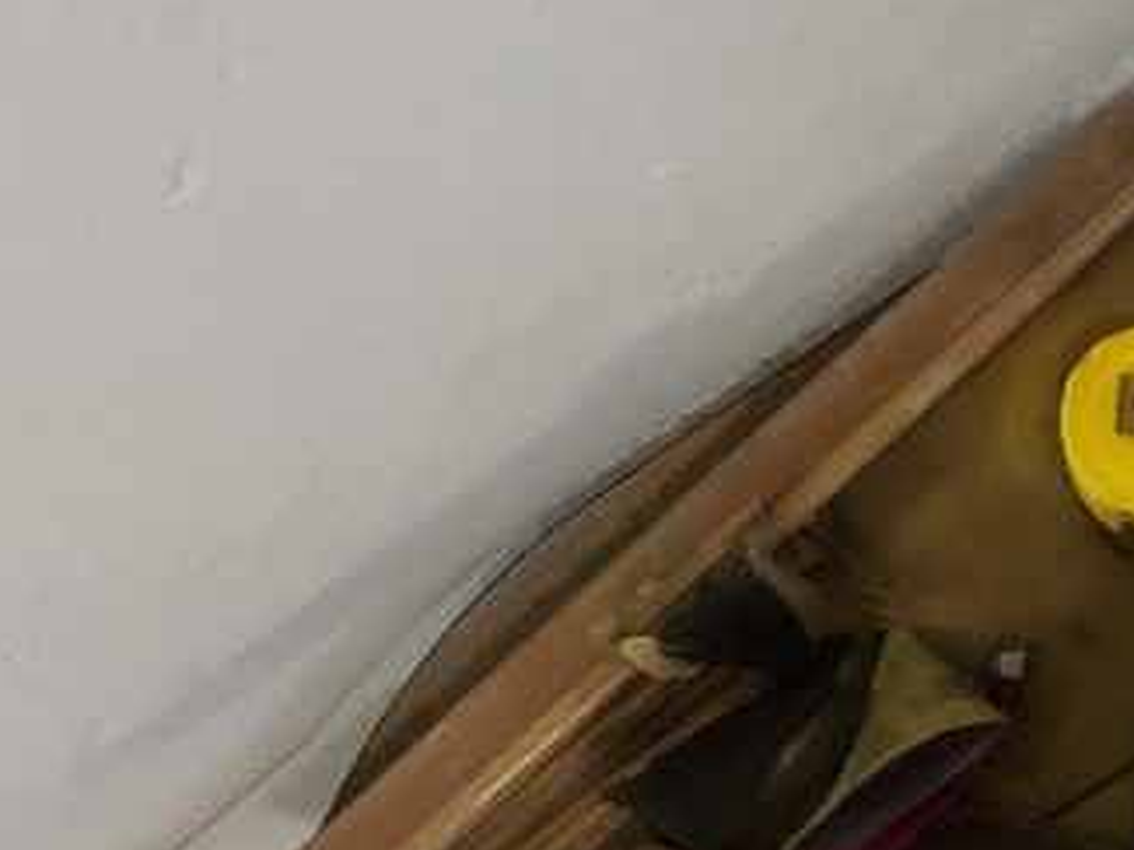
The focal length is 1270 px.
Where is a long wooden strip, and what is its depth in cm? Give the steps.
Pixel: (467, 788)
Opposite edges: (567, 604), (635, 678)
Size in the image = √((635 - 567)² + (678 - 604)²) = 100 px
Real size ≈ 4.3 cm
Depth = focal length × real size / size in the image = 1270 × 4.3 / 100 = 54.6 cm
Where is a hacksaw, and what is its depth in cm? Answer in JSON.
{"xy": [967, 848], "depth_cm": 50.2}
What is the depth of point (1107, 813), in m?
0.498
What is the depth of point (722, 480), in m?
0.548
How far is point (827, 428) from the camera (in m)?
0.540
